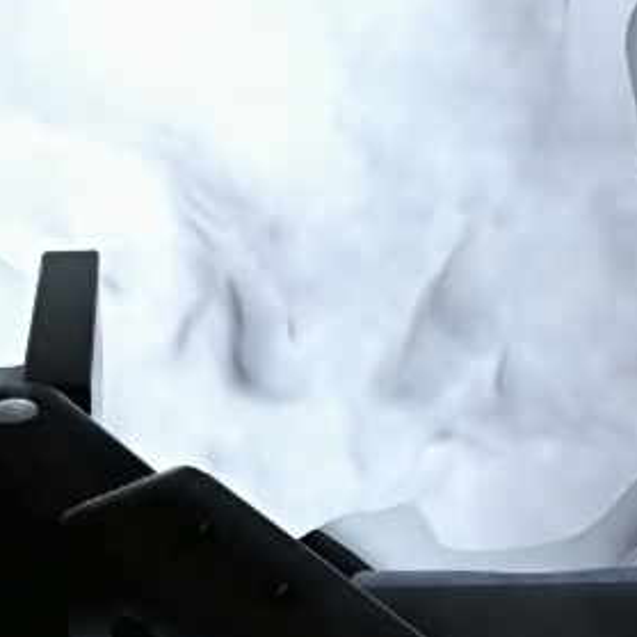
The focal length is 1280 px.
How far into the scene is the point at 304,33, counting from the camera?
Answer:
Approximately 25.5 centimeters.
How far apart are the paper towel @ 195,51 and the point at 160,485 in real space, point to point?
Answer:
roughly 17.4 centimeters
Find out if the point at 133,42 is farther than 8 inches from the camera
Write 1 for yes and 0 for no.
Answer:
1
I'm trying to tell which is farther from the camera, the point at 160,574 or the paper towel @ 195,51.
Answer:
The farther one is the paper towel @ 195,51.
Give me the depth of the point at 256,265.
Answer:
Approximately 27.8 centimeters.
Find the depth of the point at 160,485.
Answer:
The point at 160,485 sits about 9.8 centimeters away.
